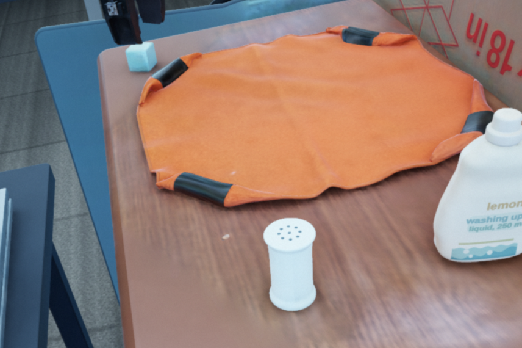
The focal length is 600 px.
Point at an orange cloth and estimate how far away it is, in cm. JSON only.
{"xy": [224, 151], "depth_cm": 50.6}
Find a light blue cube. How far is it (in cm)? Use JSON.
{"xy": [138, 61], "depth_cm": 65.9}
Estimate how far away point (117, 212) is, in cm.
46.9
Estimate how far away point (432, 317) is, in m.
0.346
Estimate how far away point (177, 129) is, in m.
0.549
